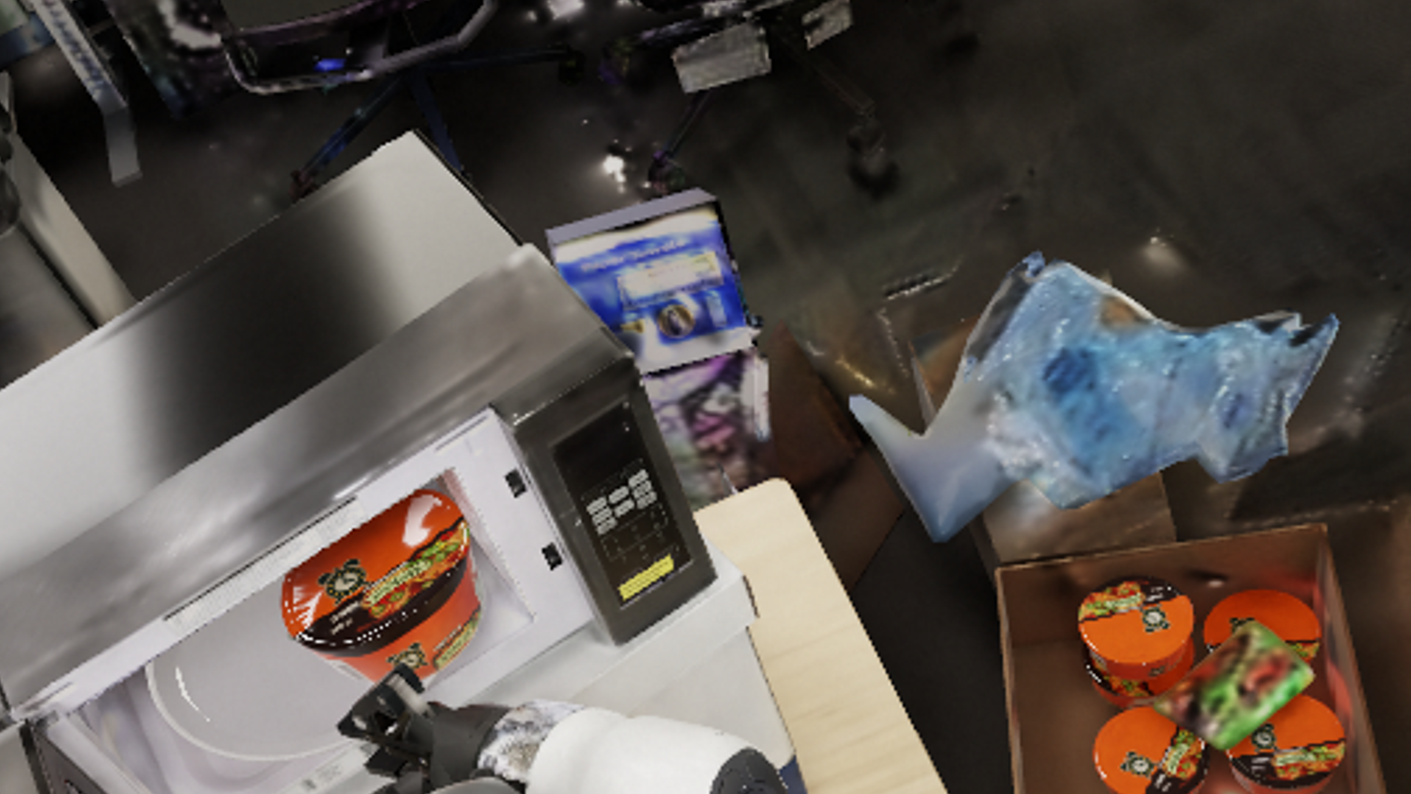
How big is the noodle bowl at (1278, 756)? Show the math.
Actual span ≈ 13.8 cm
Edges: (1248, 791), (1337, 718)
Span in pixels = sqrt((1337 - 1248)^2 + (791 - 718)^2) = 115 px
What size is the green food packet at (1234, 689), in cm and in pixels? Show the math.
Actual span ≈ 17.2 cm
Edges: (1187, 730), (1287, 644)
Span in pixels = sqrt((1287 - 1187)^2 + (730 - 644)^2) = 132 px
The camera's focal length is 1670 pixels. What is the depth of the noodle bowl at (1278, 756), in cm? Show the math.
Depth = focal length * actual span / span in pixels = 1670 * 13.8 / 115 = 200.4 cm
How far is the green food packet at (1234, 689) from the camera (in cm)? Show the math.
Depth = focal length * actual span / span in pixels = 1670 * 17.2 / 132 = 217.6 cm
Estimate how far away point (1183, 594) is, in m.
2.135
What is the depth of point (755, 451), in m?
2.284
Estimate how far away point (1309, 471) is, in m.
2.365
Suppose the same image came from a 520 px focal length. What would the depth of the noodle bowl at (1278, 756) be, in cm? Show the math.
Depth = focal length * actual span / span in pixels = 520 * 13.8 / 115 = 62.4 cm
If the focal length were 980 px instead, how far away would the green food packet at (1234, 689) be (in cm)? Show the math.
Depth = focal length * actual span / span in pixels = 980 * 17.2 / 132 = 127.7 cm
